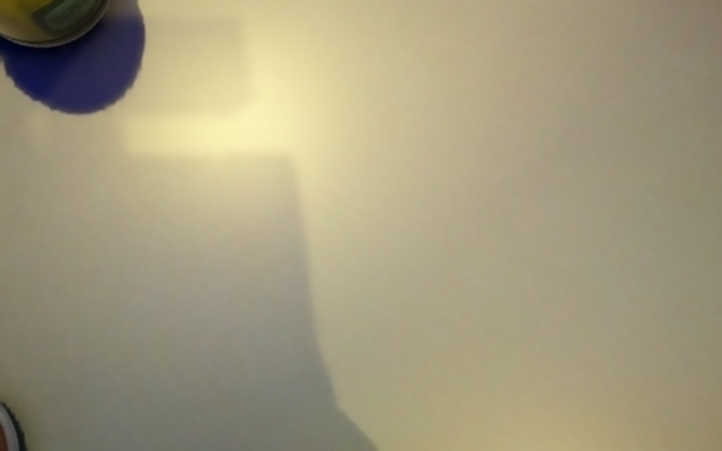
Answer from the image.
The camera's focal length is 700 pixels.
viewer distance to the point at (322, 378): 24 cm.
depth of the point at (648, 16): 26 cm.
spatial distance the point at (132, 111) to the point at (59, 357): 9 cm.
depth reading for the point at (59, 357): 24 cm.
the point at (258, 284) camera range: 24 cm.
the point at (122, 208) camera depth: 25 cm.
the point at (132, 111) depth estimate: 25 cm.
